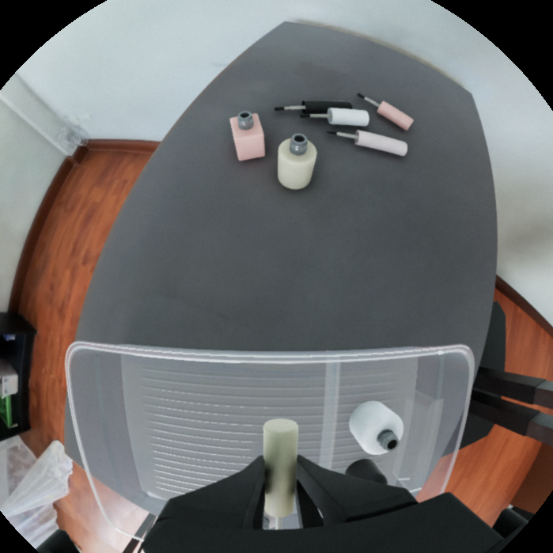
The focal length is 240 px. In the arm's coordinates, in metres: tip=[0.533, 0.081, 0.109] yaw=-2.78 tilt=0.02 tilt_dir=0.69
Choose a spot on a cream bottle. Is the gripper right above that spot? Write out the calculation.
Cream bottle: at (291, 168)
Going straight down, the gripper lands at: (277, 416)
Error right in the picture: about 0.010 m
Error up in the picture: about 0.188 m
Picture right, in the arm's axes = (cos(yaw), sin(yaw)) = (cos(-2.78), sin(-2.78)) = (-0.935, -0.354)
Picture up, in the arm's axes = (-sin(yaw), cos(yaw)) = (0.354, -0.935)
Move = error right * picture right + error up * picture up = 0.010 * (-0.935, -0.354) + 0.188 * (0.354, -0.935) = (0.057, -0.179) m
New position = tip + move = (0.533, 0.081) + (0.057, -0.179) = (0.590, -0.098) m
Distance to move = sqrt(0.057^2 + (-0.179)^2) = 0.188 m
Lined up (within 0.02 m)? 0.188 >= 0.02, so no
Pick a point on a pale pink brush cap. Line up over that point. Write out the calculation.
Pale pink brush cap: at (381, 142)
Going straight down, the gripper lands at: (277, 416)
Error right in the picture: about 0.103 m
Error up in the picture: about 0.247 m
Picture right, in the arm's axes = (cos(yaw), sin(yaw)) = (cos(-2.78), sin(-2.78)) = (-0.935, -0.354)
Picture up, in the arm's axes = (-sin(yaw), cos(yaw)) = (0.354, -0.935)
Move = error right * picture right + error up * picture up = 0.103 * (-0.935, -0.354) + 0.247 * (0.354, -0.935) = (-0.009, -0.267) m
New position = tip + move = (0.533, 0.081) + (-0.009, -0.267) = (0.524, -0.186) m
Distance to move = sqrt((-0.009)^2 + (-0.267)^2) = 0.267 m
Lined up before moving (within 0.02 m)? 0.267 >= 0.02, so no
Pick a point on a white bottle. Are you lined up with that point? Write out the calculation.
White bottle: at (380, 429)
Going straight down, the gripper lands at: (277, 416)
Error right in the picture: about 0.072 m
Error up in the picture: about 0.000 m
Picture right, in the arm's axes = (cos(yaw), sin(yaw)) = (cos(-2.78), sin(-2.78)) = (-0.935, -0.354)
Picture up, in the arm's axes = (-sin(yaw), cos(yaw)) = (0.354, -0.935)
Move = error right * picture right + error up * picture up = 0.072 * (-0.935, -0.354) + 0.000 * (0.354, -0.935) = (-0.067, -0.025) m
New position = tip + move = (0.533, 0.081) + (-0.067, -0.025) = (0.466, 0.056) m
Distance to move = sqrt((-0.067)^2 + (-0.025)^2) = 0.072 m
Lined up (within 0.02 m)? 0.072 >= 0.02, so no
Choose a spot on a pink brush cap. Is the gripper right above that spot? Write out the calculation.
Pink brush cap: at (381, 109)
Going straight down, the gripper lands at: (277, 416)
Error right in the picture: about 0.120 m
Error up in the picture: about 0.308 m
Picture right, in the arm's axes = (cos(yaw), sin(yaw)) = (cos(-2.78), sin(-2.78)) = (-0.935, -0.354)
Picture up, in the arm's axes = (-sin(yaw), cos(yaw)) = (0.354, -0.935)
Move = error right * picture right + error up * picture up = 0.120 * (-0.935, -0.354) + 0.308 * (0.354, -0.935) = (-0.003, -0.330) m
New position = tip + move = (0.533, 0.081) + (-0.003, -0.330) = (0.530, -0.249) m
Distance to move = sqrt((-0.003)^2 + (-0.330)^2) = 0.330 m
Lined up (within 0.02 m)? 0.330 >= 0.02, so no
